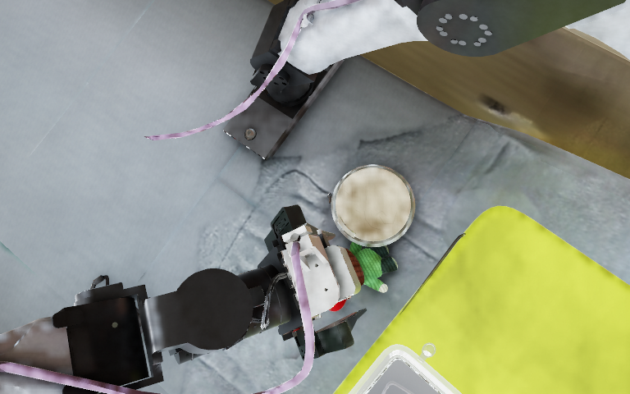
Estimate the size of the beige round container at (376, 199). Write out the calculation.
Physical size ≈ 10.3 cm
Opposite edges: (343, 235), (402, 176)
Size in the image = √((402 − 343)² + (235 − 176)²) = 83 px
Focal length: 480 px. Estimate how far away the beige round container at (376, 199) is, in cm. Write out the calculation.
Depth = focal length × physical size ÷ size in the image = 480 × 10.3 ÷ 83 = 59.6 cm
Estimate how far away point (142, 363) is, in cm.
38.4
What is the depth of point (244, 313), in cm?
34.2
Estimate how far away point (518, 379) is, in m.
0.410
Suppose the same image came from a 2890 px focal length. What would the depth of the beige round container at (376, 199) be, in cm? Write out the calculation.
Depth = focal length × physical size ÷ size in the image = 2890 × 10.3 ÷ 83 = 358.6 cm
